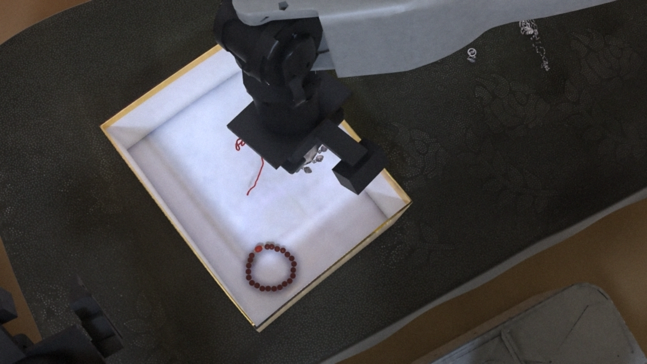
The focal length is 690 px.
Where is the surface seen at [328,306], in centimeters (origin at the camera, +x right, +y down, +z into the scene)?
(0.7, 16.4, 90.8)

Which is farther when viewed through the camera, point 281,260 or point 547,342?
point 547,342

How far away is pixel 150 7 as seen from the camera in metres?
1.011

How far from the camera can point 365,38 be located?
19.48 inches

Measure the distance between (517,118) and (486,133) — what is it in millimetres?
52

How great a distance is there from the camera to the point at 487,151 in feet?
3.200

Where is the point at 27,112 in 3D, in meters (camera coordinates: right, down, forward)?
(-0.413, -0.097, 0.960)

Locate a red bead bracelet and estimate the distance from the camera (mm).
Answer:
(248, 270), 905 mm

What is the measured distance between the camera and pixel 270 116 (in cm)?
59.7

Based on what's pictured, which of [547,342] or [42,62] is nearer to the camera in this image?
[42,62]

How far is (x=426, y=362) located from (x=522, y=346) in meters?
0.156

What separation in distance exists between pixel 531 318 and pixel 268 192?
49.5cm

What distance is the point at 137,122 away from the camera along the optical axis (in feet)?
2.969

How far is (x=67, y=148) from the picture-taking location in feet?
3.112

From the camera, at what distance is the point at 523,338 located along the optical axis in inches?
43.63

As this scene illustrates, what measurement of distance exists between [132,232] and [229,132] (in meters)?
0.191

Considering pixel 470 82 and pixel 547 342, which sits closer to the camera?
pixel 470 82

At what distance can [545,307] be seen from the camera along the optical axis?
1124 mm
